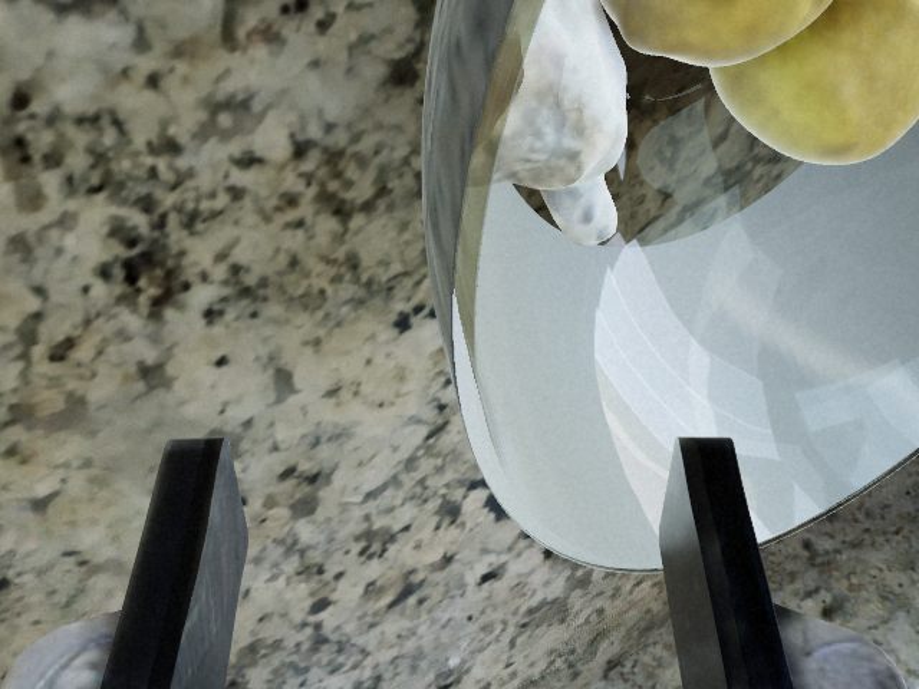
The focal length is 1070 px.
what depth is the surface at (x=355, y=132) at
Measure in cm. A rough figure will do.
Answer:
27
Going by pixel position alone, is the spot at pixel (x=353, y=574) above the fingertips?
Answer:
no
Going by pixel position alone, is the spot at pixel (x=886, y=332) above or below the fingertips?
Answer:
above
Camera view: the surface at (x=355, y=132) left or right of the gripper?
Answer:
left
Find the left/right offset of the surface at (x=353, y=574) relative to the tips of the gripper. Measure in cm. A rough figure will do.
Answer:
left by 4
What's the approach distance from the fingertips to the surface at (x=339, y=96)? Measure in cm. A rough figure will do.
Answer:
14
